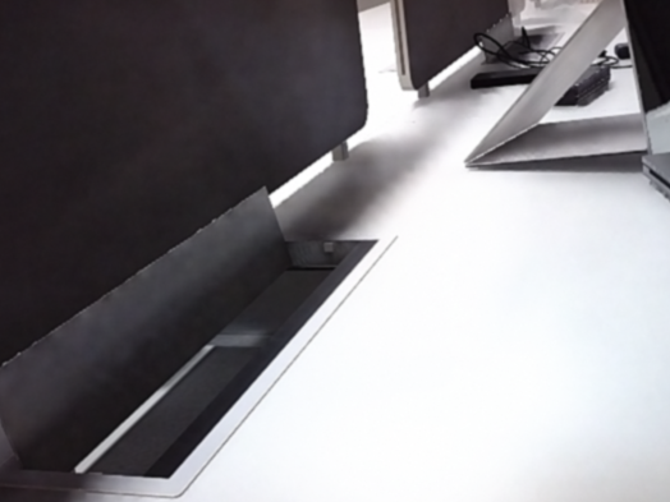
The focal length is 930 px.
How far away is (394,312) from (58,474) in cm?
24.9

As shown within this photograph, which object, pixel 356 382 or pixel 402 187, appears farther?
pixel 402 187

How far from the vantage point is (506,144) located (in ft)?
3.465

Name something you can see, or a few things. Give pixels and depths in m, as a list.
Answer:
- hatch cover (133, 331): 0.617 m

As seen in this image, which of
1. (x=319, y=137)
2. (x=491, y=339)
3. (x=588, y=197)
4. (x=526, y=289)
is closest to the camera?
(x=491, y=339)

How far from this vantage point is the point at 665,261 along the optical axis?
0.666m

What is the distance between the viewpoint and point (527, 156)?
96.6 centimetres

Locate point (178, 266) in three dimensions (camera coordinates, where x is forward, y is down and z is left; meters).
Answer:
(0.677, 0.011, 0.112)

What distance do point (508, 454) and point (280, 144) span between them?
545mm

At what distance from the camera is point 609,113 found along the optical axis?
46.38 inches

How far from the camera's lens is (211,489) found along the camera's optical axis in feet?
1.525

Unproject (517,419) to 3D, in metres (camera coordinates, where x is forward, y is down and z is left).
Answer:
(0.484, 0.089, -0.096)

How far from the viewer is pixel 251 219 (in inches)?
30.92

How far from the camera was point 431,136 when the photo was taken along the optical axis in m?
1.186

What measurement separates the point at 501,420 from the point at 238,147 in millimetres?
444

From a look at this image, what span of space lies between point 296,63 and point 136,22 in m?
0.303

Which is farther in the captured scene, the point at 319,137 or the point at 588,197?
the point at 319,137

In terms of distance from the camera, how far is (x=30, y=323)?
1.916ft
